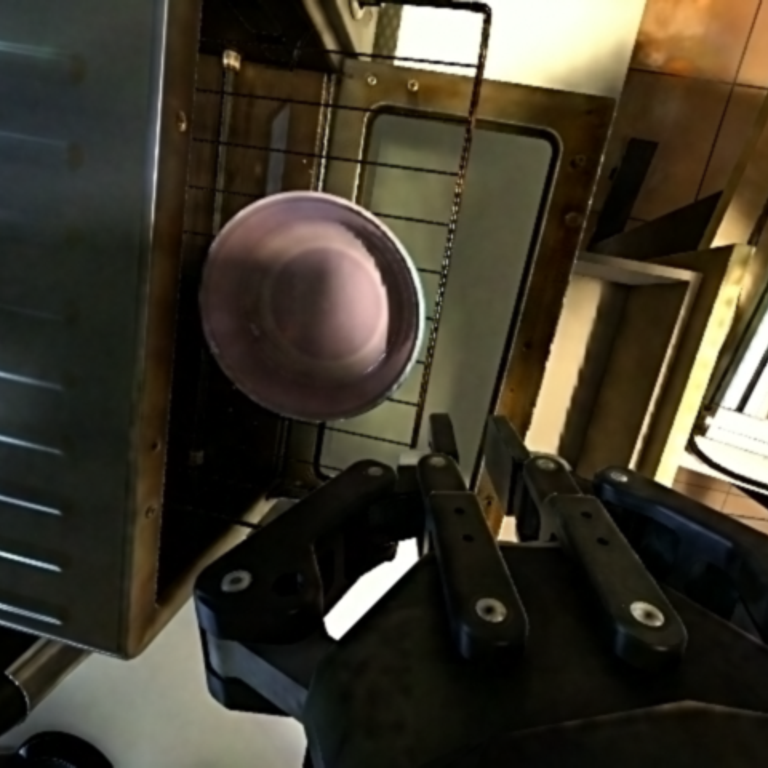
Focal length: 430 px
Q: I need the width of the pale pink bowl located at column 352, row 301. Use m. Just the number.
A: 0.12
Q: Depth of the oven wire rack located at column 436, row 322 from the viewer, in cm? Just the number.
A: 25
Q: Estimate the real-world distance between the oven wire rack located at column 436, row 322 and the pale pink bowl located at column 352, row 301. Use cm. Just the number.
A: 5
